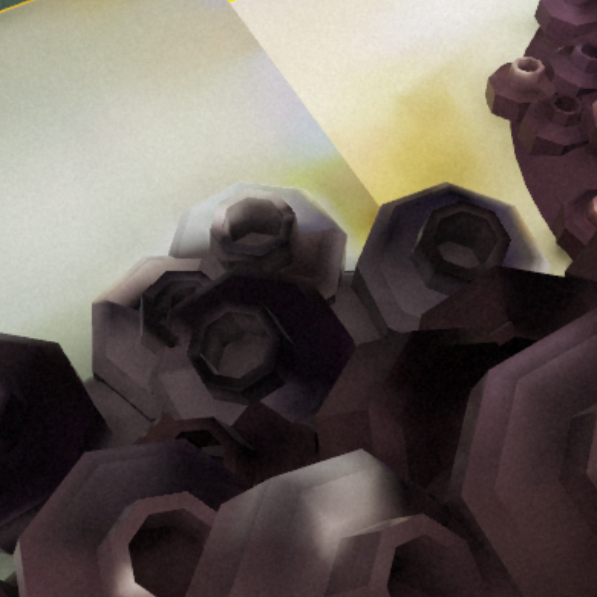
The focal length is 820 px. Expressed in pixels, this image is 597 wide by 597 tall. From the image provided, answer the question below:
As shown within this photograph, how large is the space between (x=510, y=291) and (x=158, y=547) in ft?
0.29

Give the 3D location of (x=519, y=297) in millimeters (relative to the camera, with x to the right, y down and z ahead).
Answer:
(47, 0, 175)

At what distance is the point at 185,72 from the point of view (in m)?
0.28

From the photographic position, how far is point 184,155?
25.9 cm

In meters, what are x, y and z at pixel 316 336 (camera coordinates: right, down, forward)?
(0.004, 0.009, 0.186)

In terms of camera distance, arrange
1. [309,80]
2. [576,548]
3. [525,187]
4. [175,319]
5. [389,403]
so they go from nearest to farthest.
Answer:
[576,548] → [389,403] → [175,319] → [525,187] → [309,80]

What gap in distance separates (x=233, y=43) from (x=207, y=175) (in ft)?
0.19

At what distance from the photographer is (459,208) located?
20.4 cm

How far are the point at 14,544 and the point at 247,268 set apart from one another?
0.271 ft

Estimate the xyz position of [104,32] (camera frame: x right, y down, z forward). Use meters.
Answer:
(-0.067, -0.091, 0.288)

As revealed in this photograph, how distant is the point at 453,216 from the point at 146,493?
0.10 metres

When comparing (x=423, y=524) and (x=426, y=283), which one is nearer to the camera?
(x=423, y=524)

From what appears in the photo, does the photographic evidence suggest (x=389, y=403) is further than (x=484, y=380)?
Yes

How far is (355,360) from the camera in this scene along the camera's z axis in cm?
16.2

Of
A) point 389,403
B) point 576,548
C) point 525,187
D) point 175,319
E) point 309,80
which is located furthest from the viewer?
point 309,80

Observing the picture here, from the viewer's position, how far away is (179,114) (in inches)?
10.56

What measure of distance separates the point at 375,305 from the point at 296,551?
10.2 centimetres

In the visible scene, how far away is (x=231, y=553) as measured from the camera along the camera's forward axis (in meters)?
0.12

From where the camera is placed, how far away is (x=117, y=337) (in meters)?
0.20

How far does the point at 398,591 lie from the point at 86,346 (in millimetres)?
127

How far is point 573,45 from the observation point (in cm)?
27.2

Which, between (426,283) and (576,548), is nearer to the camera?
(576,548)

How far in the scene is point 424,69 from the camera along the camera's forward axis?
27.8cm
